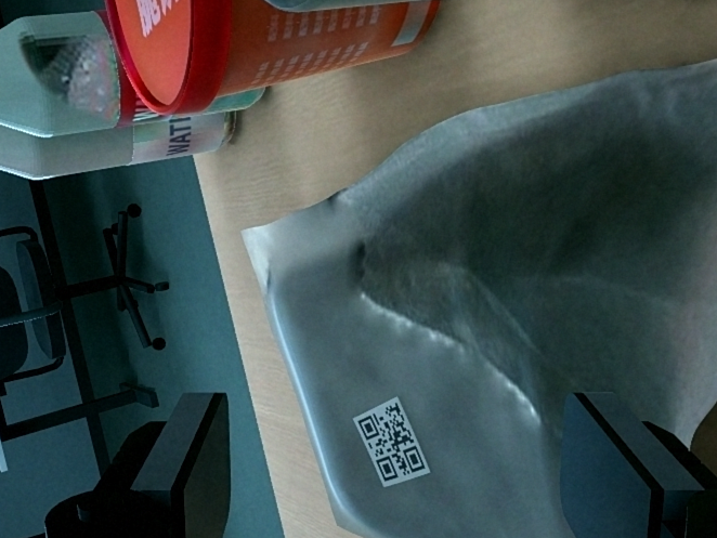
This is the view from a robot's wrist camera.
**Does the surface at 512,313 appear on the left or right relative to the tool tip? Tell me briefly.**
Right, that's it.

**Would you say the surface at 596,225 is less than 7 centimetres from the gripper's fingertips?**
nope

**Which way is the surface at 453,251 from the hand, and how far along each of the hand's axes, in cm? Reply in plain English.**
To get to the surface at 453,251: 2.9 centimetres to the right, 0.5 centimetres up and 14.7 centimetres forward.

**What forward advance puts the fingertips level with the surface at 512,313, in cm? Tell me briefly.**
10.9 centimetres from the fingertips.

